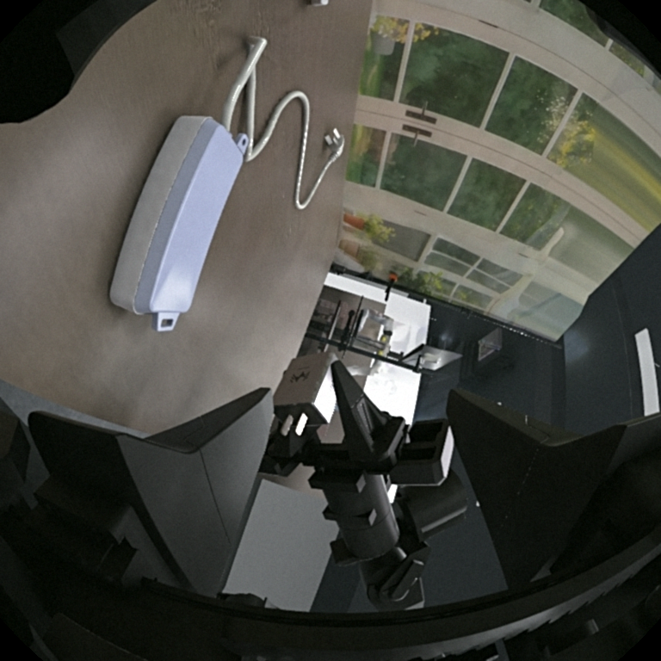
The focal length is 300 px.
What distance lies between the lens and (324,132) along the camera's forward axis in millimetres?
414

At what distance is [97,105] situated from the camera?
2.91 inches

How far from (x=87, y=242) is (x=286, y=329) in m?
0.563

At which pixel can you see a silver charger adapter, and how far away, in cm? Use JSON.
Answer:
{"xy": [298, 398], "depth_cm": 20.5}

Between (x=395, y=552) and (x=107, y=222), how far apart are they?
0.374 metres

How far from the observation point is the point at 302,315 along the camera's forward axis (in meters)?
0.835

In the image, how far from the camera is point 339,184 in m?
0.709

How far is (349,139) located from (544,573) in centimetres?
76.6

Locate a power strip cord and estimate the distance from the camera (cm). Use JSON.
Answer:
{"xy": [253, 56], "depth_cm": 12.2}

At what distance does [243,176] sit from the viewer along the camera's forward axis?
0.769 feet

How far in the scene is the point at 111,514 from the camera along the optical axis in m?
0.034

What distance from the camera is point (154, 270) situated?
128mm

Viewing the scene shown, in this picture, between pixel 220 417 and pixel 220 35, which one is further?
pixel 220 35

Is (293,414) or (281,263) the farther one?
(281,263)

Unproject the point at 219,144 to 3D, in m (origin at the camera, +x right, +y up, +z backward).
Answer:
(-0.059, 0.099, -0.132)

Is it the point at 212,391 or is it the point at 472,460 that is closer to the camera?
the point at 472,460

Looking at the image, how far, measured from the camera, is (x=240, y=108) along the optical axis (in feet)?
0.588

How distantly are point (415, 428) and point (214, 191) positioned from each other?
22.9 cm

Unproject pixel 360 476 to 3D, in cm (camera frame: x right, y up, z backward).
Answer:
(2.4, -11.8, -22.4)
